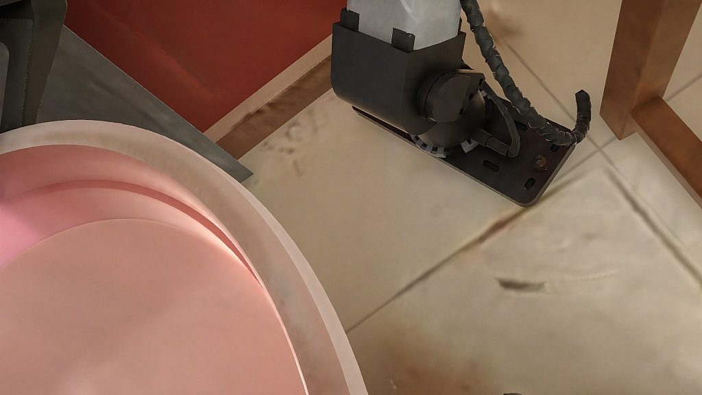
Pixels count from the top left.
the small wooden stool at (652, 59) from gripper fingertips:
31.4 cm.
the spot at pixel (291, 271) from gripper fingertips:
4.3 cm.
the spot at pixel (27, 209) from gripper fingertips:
17.4 cm.
